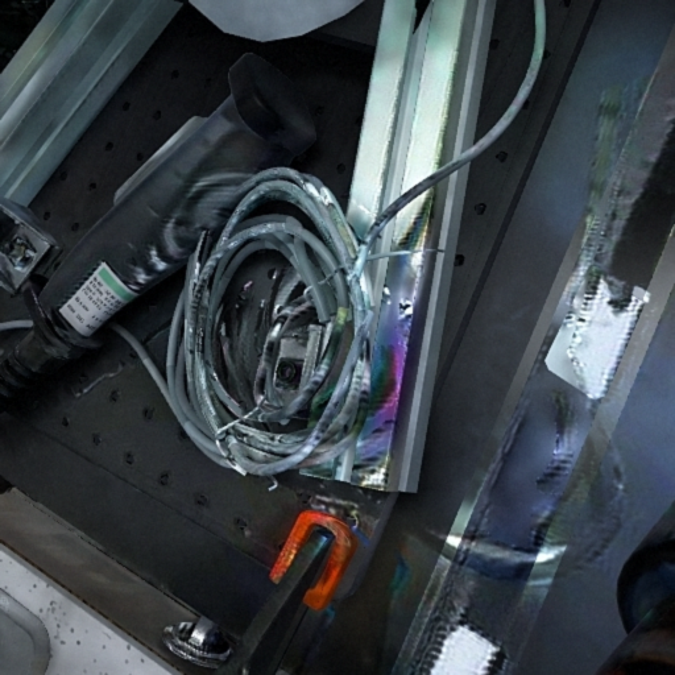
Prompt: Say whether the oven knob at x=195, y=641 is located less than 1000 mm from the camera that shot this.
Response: Yes.

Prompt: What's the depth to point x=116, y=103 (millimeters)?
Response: 467

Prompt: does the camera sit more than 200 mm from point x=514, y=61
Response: Yes.

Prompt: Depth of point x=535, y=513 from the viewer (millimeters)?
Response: 334

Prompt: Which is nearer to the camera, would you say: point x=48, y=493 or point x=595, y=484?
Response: point x=595, y=484

